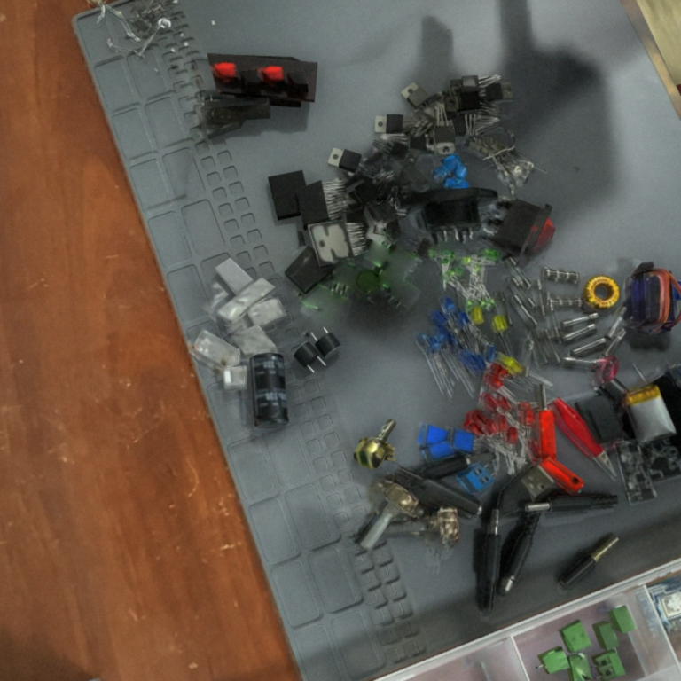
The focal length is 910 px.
How far off is the dark blue electronic component at <652, 305> from whoever took this picture? (in centimeters)
The camera sees the dark blue electronic component at <652, 305> at a depth of 48.6 cm.

Find the depth of the black block at <304, 271>. (in centimeters)
As far as I can tell, the black block at <304, 271> is 50.7 cm from the camera.

At what distance from the camera does the spot at pixel <629, 96> appear? (in centimeters)
In this image, the depth of the spot at pixel <629, 96> is roughly 53.6 cm.

